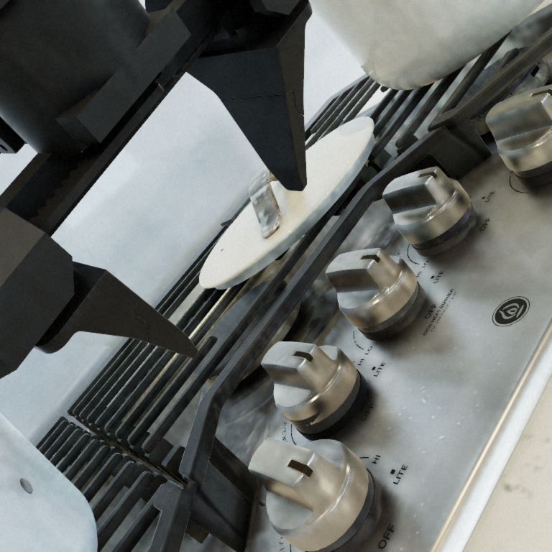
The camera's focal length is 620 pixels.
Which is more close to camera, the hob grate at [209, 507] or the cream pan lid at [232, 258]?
hob grate
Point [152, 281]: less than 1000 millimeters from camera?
yes
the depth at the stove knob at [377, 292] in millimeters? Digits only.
310
